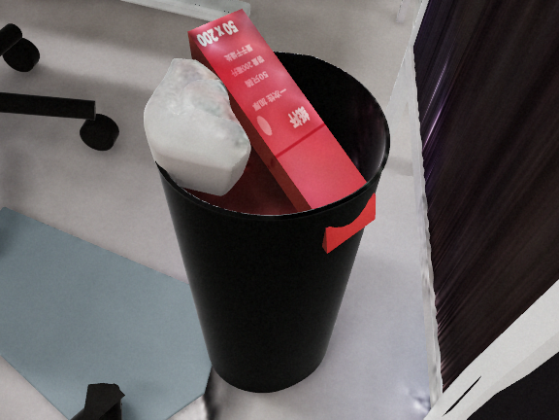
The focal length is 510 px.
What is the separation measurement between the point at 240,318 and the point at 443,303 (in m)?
0.208

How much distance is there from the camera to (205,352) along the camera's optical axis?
0.659m

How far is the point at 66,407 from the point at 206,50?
1.421 feet

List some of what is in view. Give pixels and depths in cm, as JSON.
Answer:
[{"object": "office chair", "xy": [18, 54], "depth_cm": 92.0}, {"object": "waste bin", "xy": [257, 340], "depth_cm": 56.0}]

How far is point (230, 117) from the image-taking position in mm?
465

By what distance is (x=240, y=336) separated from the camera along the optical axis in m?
0.558

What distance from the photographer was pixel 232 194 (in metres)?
0.553

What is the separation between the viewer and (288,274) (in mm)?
490

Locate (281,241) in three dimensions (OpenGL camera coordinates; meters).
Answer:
(0.002, -0.028, -0.455)

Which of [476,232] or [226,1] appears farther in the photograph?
[226,1]

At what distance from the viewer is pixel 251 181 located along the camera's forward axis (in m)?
0.569

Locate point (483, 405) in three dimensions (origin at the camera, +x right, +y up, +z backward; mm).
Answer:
(151, -144, -376)

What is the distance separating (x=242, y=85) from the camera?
1.689 feet

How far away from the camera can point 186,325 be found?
0.679 meters

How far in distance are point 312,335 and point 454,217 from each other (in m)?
0.210

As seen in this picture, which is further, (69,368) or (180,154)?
(69,368)

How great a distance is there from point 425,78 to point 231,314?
38.3 cm
